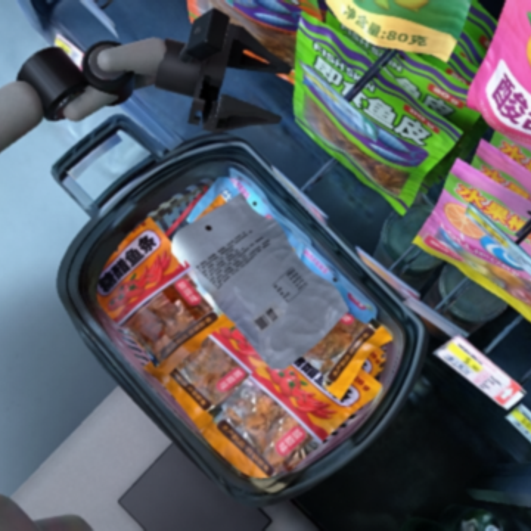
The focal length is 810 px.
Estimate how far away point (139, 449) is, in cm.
130.7
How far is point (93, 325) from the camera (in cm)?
114.0
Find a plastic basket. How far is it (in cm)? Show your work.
Location: (244, 161)
Opposite edges: (72, 146), (364, 449)
Apparent span = sqrt((364 - 72)^2 + (449 - 146)^2) = 421 px
Actual span: about 60.4 cm
Distance = focal length * actual span / apparent span = 810 * 60.4 / 421 = 116.2 cm
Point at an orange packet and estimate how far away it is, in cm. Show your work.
Location: (344, 351)
Opposite edges: (329, 333), (361, 365)
Apparent span = sqrt((361 - 329)^2 + (365 - 333)^2) = 45 px
Actual span: about 6.7 cm
Distance = focal length * actual span / apparent span = 810 * 6.7 / 45 = 120.6 cm
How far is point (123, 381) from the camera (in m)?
1.115
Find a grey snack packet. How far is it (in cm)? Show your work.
Location: (233, 273)
Opposite edges: (205, 214), (317, 344)
Apparent span = sqrt((317 - 205)^2 + (344 - 214)^2) = 172 px
Actual span: about 26.5 cm
Distance = focal length * actual span / apparent span = 810 * 26.5 / 172 = 124.8 cm
